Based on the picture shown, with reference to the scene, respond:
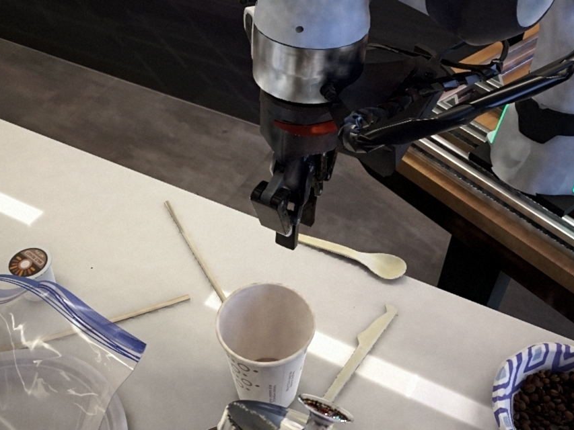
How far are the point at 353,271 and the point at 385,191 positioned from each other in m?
1.388

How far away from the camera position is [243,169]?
7.092ft

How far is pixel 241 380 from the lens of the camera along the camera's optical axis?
1.851ft

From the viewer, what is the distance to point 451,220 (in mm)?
1021

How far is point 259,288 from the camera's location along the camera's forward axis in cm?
58.0

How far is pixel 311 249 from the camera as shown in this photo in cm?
76.2

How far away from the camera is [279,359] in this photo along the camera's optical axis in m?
0.643

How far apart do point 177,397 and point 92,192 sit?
1.088 feet

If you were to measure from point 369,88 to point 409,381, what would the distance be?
0.320 metres

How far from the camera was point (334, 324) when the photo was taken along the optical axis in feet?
2.246

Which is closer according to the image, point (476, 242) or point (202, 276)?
point (202, 276)

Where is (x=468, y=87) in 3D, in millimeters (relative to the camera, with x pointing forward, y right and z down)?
(1133, 330, -232)

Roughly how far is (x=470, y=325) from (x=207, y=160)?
1.614 meters

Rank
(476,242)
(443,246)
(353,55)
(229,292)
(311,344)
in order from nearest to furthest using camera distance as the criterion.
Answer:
(353,55)
(311,344)
(229,292)
(476,242)
(443,246)

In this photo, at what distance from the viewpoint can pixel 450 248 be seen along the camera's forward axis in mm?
1071

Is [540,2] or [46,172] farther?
[46,172]

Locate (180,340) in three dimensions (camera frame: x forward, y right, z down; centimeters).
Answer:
(66.7, -11.5, 13.5)
